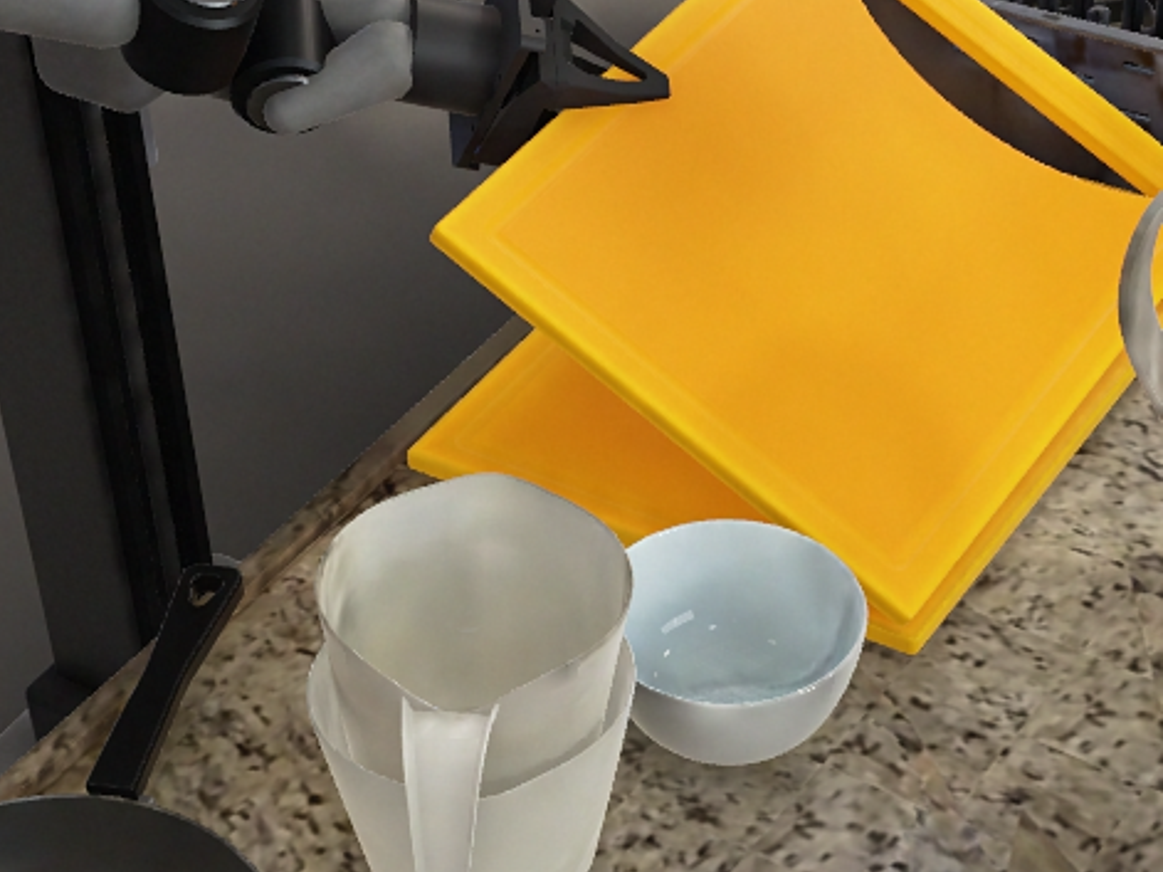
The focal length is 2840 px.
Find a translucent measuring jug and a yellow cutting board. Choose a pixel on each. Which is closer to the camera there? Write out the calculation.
Translucent measuring jug: at (411, 579), depth ≈ 126.7 cm
Yellow cutting board: at (709, 265), depth ≈ 142.8 cm
Compare the depths: 126.7 < 142.8
Closer to the camera: translucent measuring jug
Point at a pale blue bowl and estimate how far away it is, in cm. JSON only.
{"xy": [704, 626], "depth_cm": 136.6}
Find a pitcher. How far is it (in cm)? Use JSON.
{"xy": [1149, 374], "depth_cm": 132.1}
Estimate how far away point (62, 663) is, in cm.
234.8
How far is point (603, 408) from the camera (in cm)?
151.0
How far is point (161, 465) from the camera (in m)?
2.19
